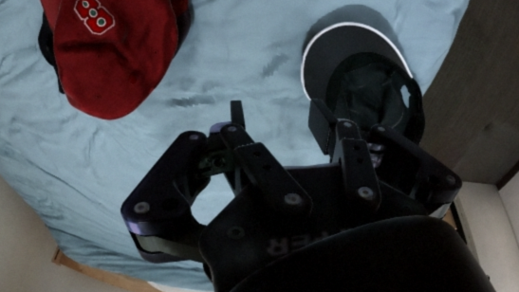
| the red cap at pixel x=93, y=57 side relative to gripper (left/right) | left |
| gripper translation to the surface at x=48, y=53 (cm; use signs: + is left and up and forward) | 33.7, 2.3, 21.5 |
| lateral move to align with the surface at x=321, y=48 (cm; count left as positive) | -9.0 |
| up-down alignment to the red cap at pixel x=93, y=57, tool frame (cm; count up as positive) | 2.6 |
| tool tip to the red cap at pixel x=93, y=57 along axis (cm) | 9.6 |
